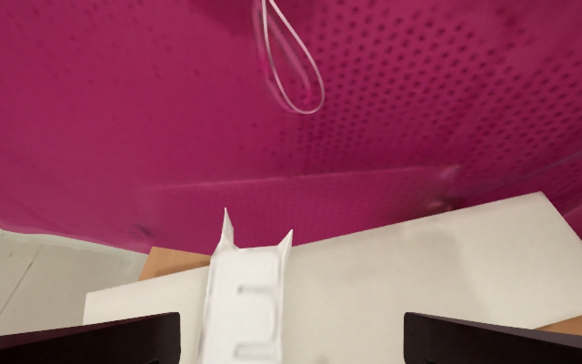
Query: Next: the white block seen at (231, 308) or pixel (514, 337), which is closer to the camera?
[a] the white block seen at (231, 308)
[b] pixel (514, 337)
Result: b
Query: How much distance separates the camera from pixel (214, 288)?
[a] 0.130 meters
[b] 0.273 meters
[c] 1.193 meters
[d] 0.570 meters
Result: a
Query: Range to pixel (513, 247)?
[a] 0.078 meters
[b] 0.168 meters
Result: b
